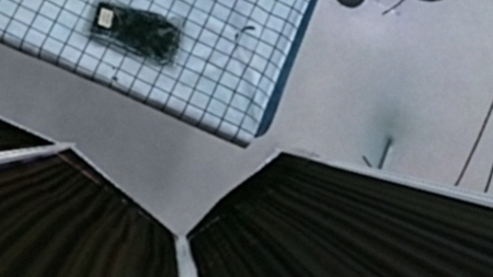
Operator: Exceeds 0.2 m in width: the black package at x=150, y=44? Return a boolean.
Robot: false
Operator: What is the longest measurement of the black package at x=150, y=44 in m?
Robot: 0.24
